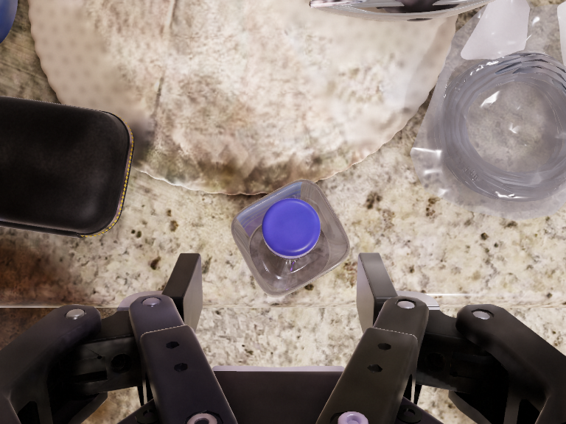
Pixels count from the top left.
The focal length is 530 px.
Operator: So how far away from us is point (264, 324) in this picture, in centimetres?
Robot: 55.1 cm
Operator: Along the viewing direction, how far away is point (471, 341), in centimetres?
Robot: 13.3 cm
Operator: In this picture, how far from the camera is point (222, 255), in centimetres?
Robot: 44.6 cm
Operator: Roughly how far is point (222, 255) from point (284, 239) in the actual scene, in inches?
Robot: 7.4 in
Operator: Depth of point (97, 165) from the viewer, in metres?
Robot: 0.396 m
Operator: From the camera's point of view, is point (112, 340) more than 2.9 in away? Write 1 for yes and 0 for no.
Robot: 1
